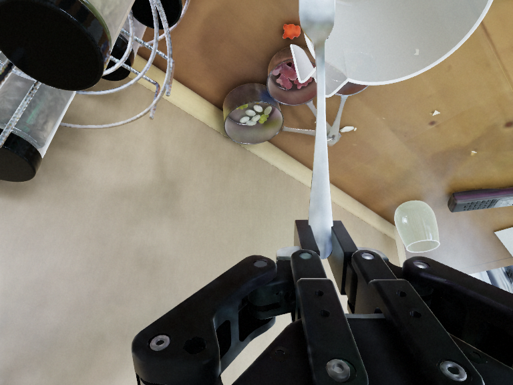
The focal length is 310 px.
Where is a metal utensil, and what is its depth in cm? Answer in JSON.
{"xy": [320, 208], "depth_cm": 15.9}
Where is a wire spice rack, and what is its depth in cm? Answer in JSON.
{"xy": [169, 76], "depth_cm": 22.1}
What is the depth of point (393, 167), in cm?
57.9
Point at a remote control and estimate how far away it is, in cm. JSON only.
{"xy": [461, 202], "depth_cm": 62.1}
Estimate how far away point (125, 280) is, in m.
0.287
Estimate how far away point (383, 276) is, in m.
0.110
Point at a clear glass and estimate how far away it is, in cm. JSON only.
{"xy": [415, 215], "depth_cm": 63.4}
